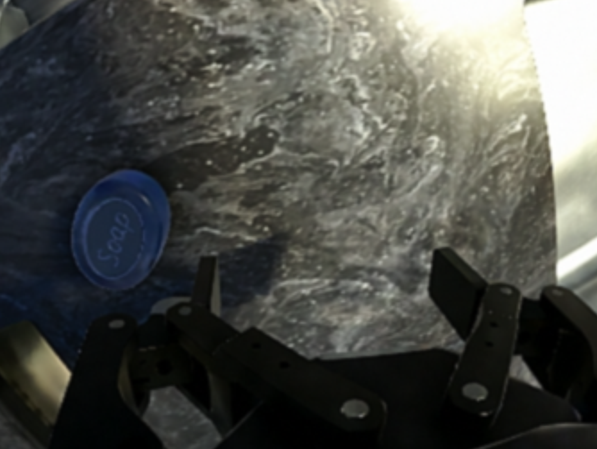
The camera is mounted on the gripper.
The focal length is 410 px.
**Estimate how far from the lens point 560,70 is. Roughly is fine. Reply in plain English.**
Depth: 38 cm.

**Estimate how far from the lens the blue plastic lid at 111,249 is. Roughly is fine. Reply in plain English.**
Depth: 22 cm.

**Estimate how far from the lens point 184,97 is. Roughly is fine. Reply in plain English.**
Depth: 22 cm.

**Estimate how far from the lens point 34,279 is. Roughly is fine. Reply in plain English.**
Depth: 25 cm.

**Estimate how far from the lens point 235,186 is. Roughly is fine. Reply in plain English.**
Depth: 24 cm.

